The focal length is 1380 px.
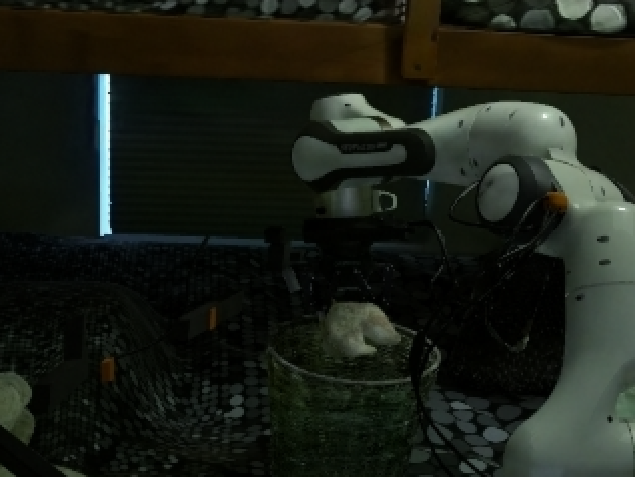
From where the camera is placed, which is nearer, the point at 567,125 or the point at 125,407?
the point at 567,125

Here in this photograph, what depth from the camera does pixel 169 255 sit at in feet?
10.485

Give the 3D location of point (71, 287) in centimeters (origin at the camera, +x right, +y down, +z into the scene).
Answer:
(-46.7, 9.4, 264.0)

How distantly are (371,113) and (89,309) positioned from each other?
76.9cm

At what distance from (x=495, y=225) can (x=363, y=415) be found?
521mm

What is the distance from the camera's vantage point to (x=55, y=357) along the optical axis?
2379mm

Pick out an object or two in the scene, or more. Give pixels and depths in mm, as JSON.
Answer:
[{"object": "white toy", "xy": [369, 327], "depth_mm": 2000}]

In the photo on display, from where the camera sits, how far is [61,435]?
224.0cm

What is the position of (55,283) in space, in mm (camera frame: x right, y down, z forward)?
(-504, 88, 2676)

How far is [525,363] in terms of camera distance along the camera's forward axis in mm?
2541

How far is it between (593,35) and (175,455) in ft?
3.150

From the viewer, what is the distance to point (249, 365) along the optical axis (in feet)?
8.488

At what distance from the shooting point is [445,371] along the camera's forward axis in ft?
8.765

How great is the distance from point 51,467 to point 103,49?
2.862 ft

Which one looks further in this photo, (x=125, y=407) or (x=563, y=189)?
(x=125, y=407)

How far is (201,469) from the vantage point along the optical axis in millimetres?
2218

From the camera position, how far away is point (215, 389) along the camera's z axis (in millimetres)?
2538
